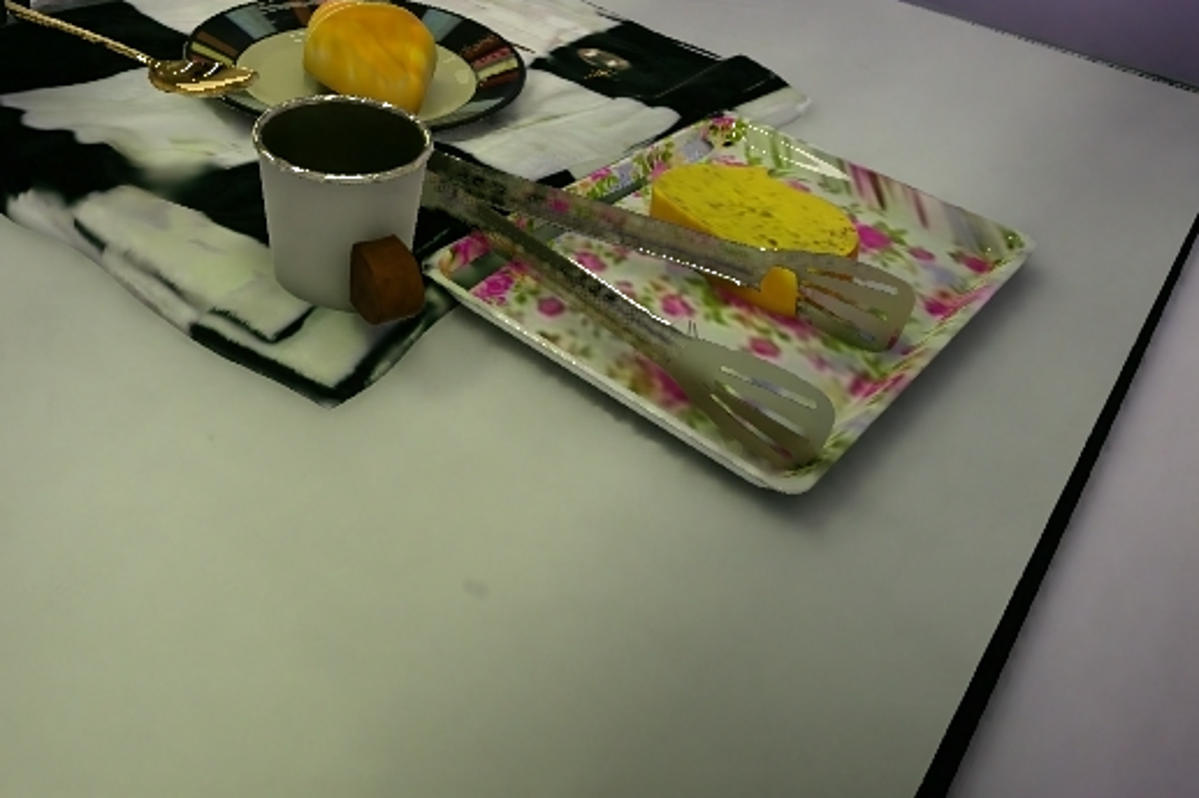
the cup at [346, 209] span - 102 millimeters
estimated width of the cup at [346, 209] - 67 millimeters
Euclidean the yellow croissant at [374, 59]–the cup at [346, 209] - 224 millimeters
